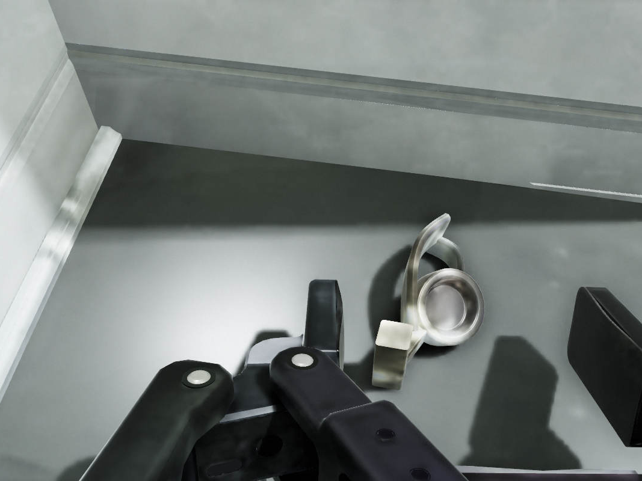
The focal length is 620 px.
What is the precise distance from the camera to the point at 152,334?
177 millimetres

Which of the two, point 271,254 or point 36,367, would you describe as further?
point 271,254

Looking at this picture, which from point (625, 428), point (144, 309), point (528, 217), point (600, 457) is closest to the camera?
point (625, 428)

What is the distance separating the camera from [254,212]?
0.202 metres

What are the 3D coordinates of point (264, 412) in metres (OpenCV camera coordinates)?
(-0.010, 0.030, 0.111)

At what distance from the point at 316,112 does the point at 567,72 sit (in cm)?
7.3

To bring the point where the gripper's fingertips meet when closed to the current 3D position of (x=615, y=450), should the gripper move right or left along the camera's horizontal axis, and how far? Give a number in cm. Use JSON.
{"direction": "right", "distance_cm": 4.2}

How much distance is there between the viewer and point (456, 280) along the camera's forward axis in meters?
0.175

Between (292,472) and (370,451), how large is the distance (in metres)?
0.037

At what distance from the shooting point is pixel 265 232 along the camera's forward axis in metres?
0.197

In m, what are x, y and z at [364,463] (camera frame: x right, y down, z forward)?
(0.006, 0.030, 0.085)

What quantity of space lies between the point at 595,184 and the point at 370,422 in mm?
147

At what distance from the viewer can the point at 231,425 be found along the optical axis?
10.9 centimetres

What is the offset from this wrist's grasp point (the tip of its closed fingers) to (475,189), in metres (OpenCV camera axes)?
(0.017, -0.035, 0.041)

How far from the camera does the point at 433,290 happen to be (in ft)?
0.575

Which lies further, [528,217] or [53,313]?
[528,217]

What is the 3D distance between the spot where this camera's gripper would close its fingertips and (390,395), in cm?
2.9

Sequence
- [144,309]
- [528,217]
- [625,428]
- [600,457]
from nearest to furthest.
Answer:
[625,428] < [600,457] < [144,309] < [528,217]

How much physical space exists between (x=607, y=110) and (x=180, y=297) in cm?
13.5

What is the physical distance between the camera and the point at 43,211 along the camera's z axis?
0.611ft

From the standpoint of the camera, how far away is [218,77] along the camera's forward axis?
0.189 meters

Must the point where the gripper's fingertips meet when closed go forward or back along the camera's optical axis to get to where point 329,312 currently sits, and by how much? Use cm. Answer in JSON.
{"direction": "back", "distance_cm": 2.8}

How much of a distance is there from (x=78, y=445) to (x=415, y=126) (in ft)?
0.430

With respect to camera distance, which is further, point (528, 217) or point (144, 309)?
point (528, 217)

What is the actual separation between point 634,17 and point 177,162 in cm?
14.2

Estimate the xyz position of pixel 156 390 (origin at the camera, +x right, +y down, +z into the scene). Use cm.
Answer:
(-2.8, 2.5, 10.6)

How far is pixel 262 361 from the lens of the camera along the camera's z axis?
126 mm
